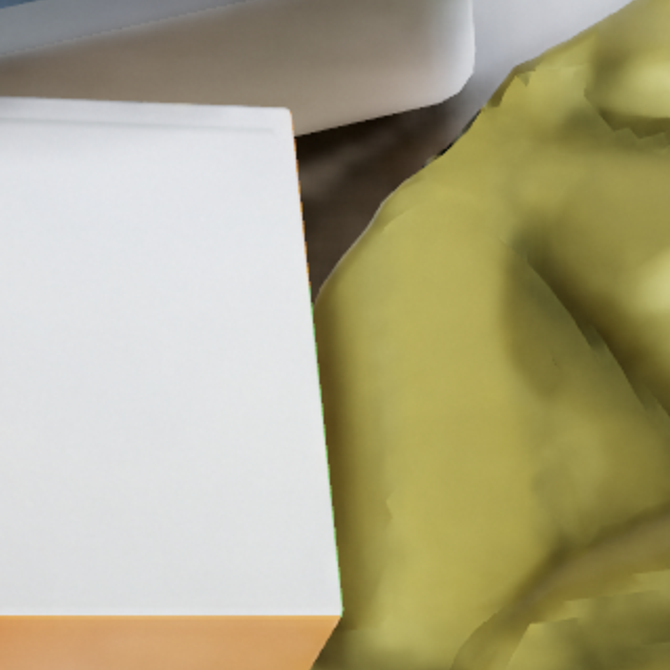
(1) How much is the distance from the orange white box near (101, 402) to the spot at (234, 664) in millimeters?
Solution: 25
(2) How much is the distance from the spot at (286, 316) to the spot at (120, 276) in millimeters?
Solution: 15
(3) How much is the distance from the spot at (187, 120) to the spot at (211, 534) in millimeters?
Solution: 41
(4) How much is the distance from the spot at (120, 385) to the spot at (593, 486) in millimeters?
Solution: 56
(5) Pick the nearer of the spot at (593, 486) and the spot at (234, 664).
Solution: spot at (234, 664)
